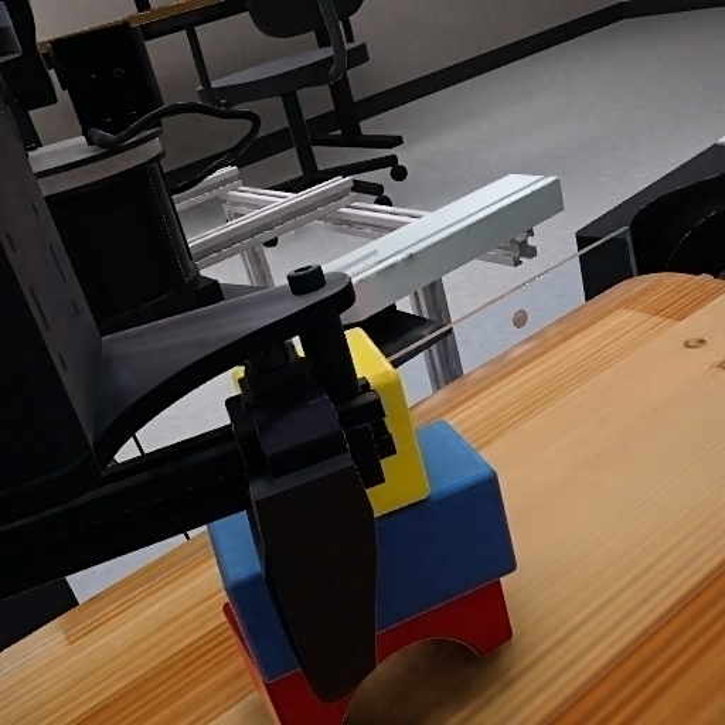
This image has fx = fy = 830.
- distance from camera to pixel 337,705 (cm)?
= 18.7
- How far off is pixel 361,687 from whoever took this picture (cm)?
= 20.6
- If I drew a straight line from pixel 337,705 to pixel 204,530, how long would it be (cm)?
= 11.2
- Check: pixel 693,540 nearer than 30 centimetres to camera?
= yes
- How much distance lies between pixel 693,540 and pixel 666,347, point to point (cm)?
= 11.2
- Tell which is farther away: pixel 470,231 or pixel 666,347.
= pixel 470,231
